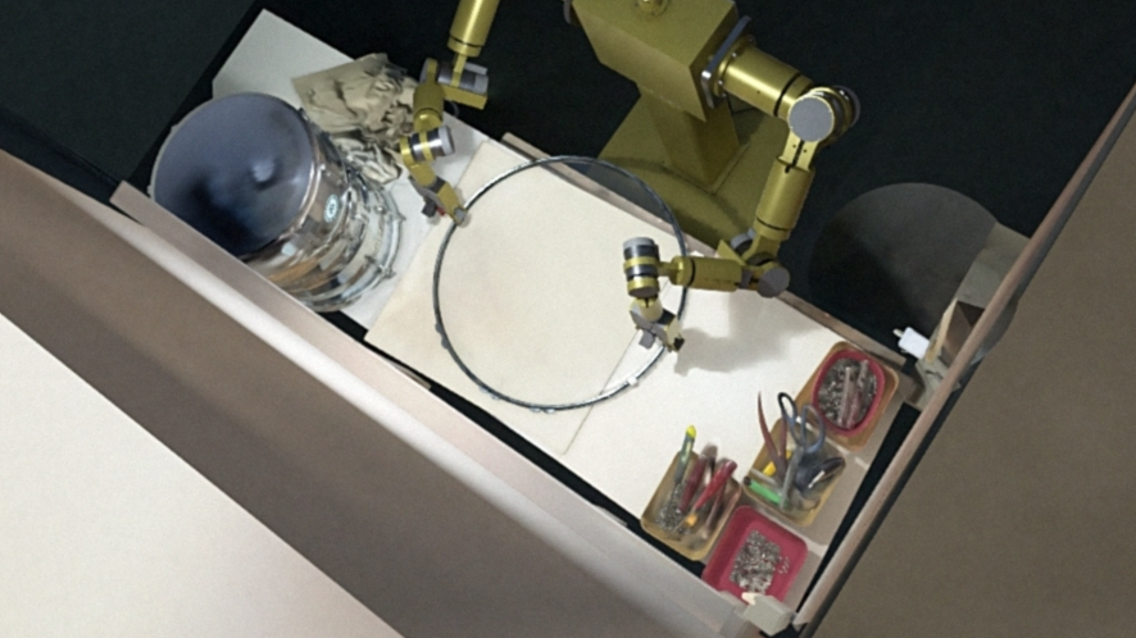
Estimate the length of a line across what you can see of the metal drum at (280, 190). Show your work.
Real span ≈ 41.3 cm
Edge pixels: (180, 121), (337, 230)
Span in pixels = √((337 - 180)² + (230 - 121)²) = 191 px
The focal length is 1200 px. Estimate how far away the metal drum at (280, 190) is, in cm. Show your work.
Distance = focal length × real span / span in pixels = 1200 × 41.3 / 191 = 259.5 cm
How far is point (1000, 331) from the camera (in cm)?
264.8
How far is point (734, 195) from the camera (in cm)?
318.3
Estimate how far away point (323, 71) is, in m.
3.037
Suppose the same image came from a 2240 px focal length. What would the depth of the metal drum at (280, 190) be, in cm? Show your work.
Distance = focal length × real span / span in pixels = 2240 × 41.3 / 191 = 484.4 cm
